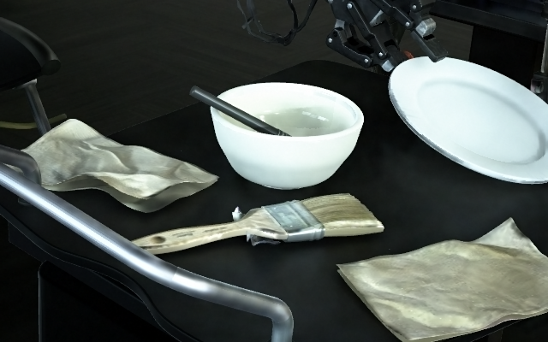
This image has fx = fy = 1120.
In the actual world, the white plate seen at (470, 126) is how far from the paint brush seen at (304, 213)?
9.6 inches
So how far away from us is the paint brush seen at (304, 213) in this picture?
35.6 inches
What distance separates the white plate seen at (470, 126) from the camera?
42.1 inches
Tell me how far into the scene the dark grey pen seen at (220, 105) sits, measured from the camera.
37.5 inches
Please tell me the depth of the crumpled beige cloth seen at (130, 173) as seen from the camera.
38.2 inches
